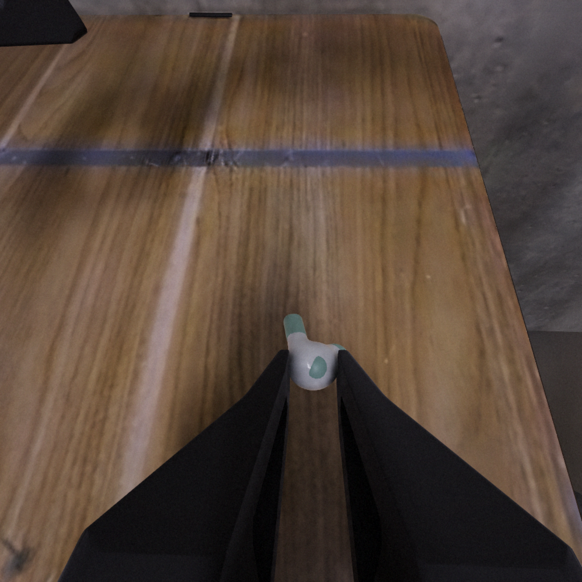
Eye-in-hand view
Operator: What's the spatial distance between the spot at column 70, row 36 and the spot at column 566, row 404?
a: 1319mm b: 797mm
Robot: a: 1319mm
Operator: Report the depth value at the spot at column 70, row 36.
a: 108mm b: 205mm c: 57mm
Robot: a: 108mm
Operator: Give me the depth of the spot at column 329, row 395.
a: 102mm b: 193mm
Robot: b: 193mm
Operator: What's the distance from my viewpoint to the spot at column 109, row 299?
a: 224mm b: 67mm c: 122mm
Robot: a: 224mm
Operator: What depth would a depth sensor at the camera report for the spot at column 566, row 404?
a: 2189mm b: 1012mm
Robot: b: 1012mm
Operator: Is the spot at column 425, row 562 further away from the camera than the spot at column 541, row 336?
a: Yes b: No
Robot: b: No
